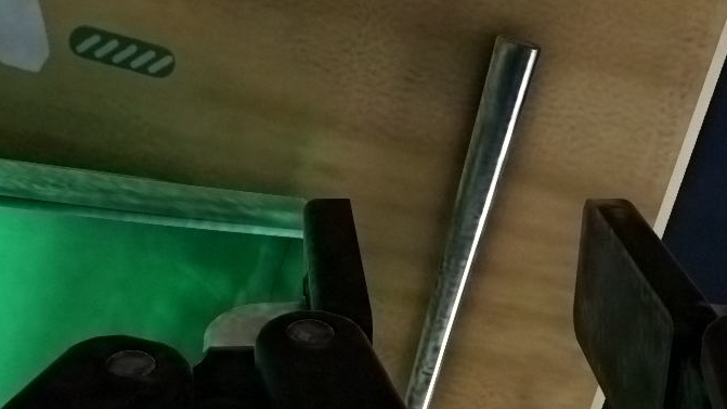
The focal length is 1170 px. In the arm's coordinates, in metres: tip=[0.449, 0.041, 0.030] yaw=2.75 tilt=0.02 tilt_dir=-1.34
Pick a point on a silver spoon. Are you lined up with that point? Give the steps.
Silver spoon: pixel (511, 50)
Spot straight below the gripper: (418, 131)
Error right in the picture ≈ 0.015 m
Error up in the picture ≈ 0.018 m
Picture right, in the arm's axes = (cos(yaw), sin(yaw)) = (cos(2.75), sin(2.75)) = (-0.924, 0.382)
Picture up, in the arm's axes = (-sin(yaw), cos(yaw)) = (-0.382, -0.924)
Move = error right × picture right + error up × picture up = 0.015 × (-0.924, 0.382) + 0.018 × (-0.382, -0.924) = (-0.021, -0.011) m
New position = tip + move = (0.449, 0.041) + (-0.021, -0.011) = (0.428, 0.030) m
Length of the move = √((-0.021)² + (-0.011)²) = 0.024 m
Lined up (within 0.02 m)? 0.024 ≥ 0.02, so no
